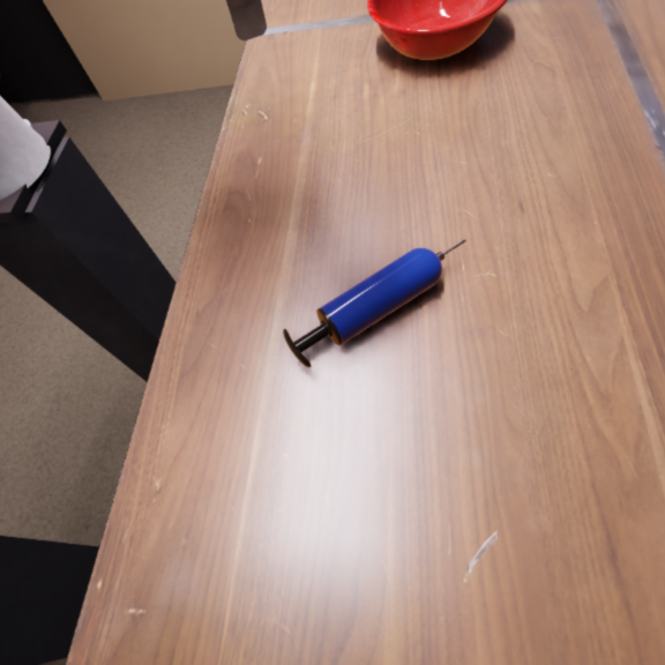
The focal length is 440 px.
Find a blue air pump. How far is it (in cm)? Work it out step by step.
Location: (337, 326)
Opposite edges: (292, 351), (439, 259)
Apparent size = sqrt((439 - 292)**2 + (351 - 259)**2) = 173 px
True size ~ 14.4 cm
Depth = focal length * true size / apparent size = 440 * 14.4 / 173 = 36.6 cm
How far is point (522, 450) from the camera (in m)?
0.32
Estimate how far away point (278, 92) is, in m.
0.57
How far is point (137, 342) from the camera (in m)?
0.87
